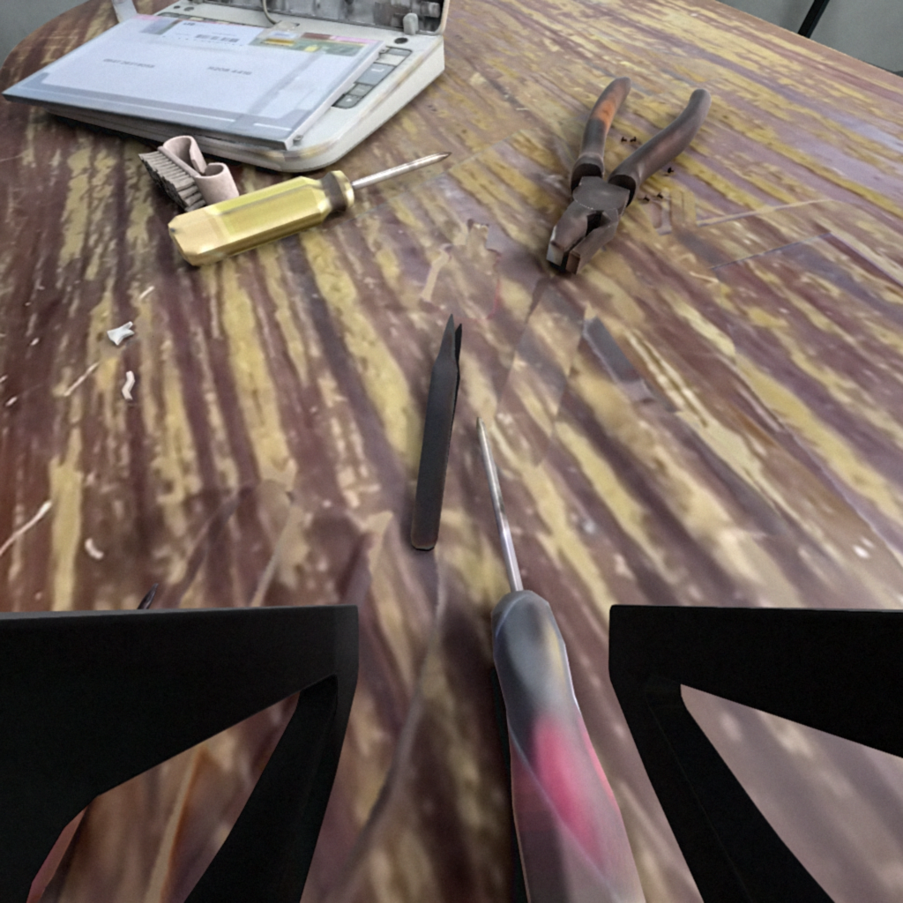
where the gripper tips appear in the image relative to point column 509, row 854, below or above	Above
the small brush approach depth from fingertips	6.2 inches
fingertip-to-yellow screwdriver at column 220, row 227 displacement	Left by 4.8 inches, up by 5.7 inches, forward by 5.2 inches
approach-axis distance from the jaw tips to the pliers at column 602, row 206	5.6 inches
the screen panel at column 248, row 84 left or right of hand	Left
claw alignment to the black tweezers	Left by 0.5 inches, up by 1.6 inches
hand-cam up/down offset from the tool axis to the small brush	Up by 7.1 inches
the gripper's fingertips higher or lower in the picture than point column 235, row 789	Higher
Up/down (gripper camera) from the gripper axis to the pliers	Up
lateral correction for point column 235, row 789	Left by 2.4 inches
